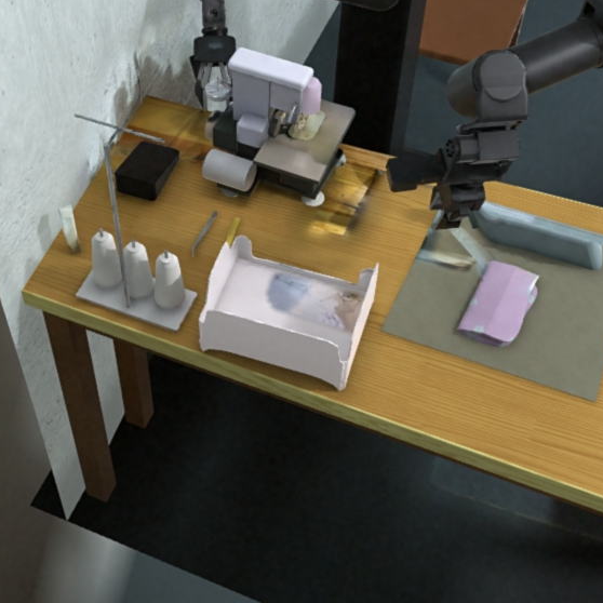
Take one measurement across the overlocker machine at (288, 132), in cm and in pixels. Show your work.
True size ≈ 24.5 cm
Opposite edges: (208, 116), (340, 143)
Apparent size = √((340 - 208)² + (143 - 116)²) = 135 px
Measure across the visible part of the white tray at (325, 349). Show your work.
True size ≈ 25.9 cm
Opposite edges: (207, 282), (364, 328)
Apparent size = √((364 - 207)² + (328 - 282)²) = 164 px
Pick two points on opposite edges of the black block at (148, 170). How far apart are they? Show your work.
True size ≈ 8.6 cm
Opposite edges: (126, 158), (166, 181)
Apparent size = √((166 - 126)² + (181 - 158)²) = 46 px
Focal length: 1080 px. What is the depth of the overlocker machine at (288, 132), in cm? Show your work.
Distance from the camera = focal length × true size / apparent size = 1080 × 24.5 / 135 = 196.0 cm
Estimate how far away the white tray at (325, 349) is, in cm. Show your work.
Distance from the camera = focal length × true size / apparent size = 1080 × 25.9 / 164 = 170.6 cm
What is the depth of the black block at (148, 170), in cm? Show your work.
Distance from the camera = focal length × true size / apparent size = 1080 × 8.6 / 46 = 201.9 cm
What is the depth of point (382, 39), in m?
2.285
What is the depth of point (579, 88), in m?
3.305
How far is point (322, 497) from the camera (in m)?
2.468
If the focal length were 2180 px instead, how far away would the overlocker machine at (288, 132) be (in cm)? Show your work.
Distance from the camera = focal length × true size / apparent size = 2180 × 24.5 / 135 = 395.6 cm
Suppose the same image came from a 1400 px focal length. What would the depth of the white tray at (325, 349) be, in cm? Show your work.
Distance from the camera = focal length × true size / apparent size = 1400 × 25.9 / 164 = 221.1 cm
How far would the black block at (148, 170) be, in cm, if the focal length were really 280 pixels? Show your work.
Distance from the camera = focal length × true size / apparent size = 280 × 8.6 / 46 = 52.3 cm
